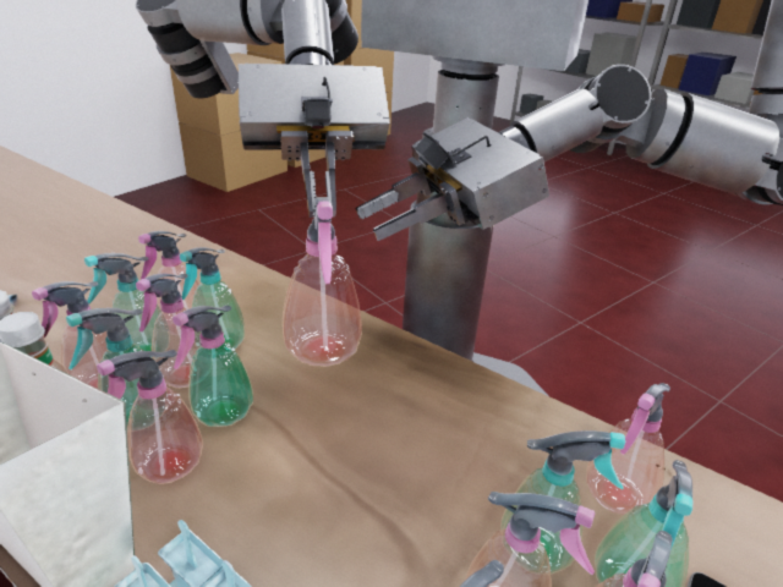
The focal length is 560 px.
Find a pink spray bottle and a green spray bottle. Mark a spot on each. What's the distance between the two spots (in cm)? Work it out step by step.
Pink spray bottle: at (153, 440), depth ≈ 66.3 cm
Green spray bottle: at (231, 389), depth ≈ 75.9 cm
Offset in the image plane ≈ 7.9 cm
Depth offset = 75.9 - 66.3 = 9.6 cm
Straight-line distance = sqrt(offset in the image plane^2 + depth offset^2) = sqrt(7.9^2 + 9.6^2) = 12.4 cm
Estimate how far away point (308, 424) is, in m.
0.804
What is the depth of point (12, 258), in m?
1.164
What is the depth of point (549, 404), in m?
0.865
